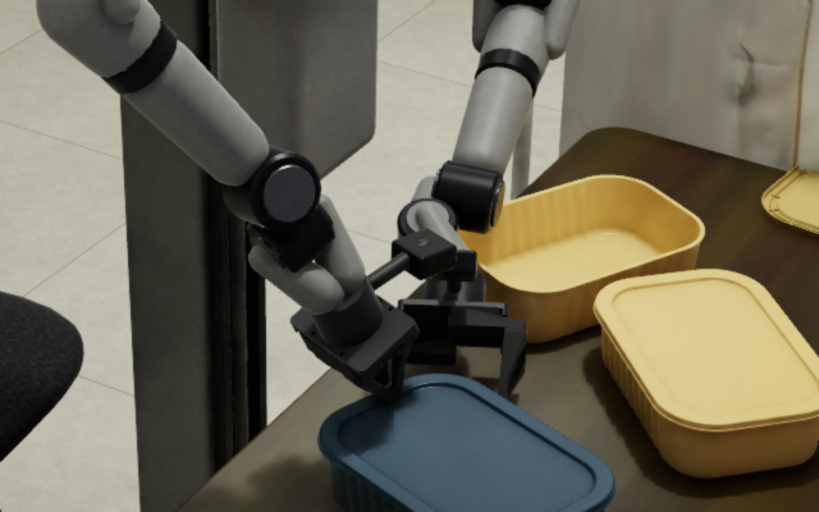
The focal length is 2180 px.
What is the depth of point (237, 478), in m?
1.91
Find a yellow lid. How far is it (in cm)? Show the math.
Position in the image: (676, 334)
Edges: (623, 361), (803, 339)
Size in the image = √((803 - 623)² + (361 - 339)²) = 181 px
True size ≈ 17.3 cm
Distance from the camera = focal length × true size / size in the image = 2180 × 17.3 / 181 = 208.4 cm
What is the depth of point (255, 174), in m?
1.71
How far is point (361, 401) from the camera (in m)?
1.90
